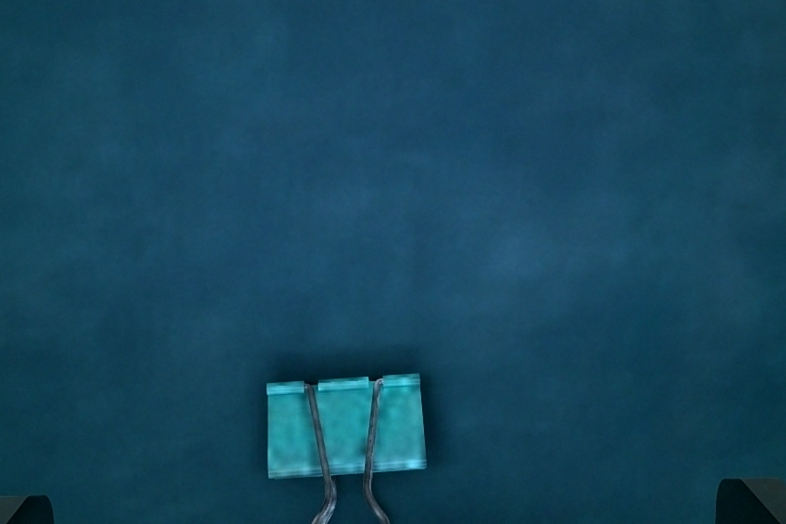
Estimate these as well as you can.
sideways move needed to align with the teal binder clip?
Left: 1.7 cm.
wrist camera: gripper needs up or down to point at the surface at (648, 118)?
Up.
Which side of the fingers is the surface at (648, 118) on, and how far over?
Right: 5.5 cm.
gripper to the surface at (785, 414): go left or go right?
Right.
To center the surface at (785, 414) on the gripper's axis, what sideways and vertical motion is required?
Right: 8.7 cm, down: 1.2 cm.
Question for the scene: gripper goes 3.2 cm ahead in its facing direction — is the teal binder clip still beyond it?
Yes.
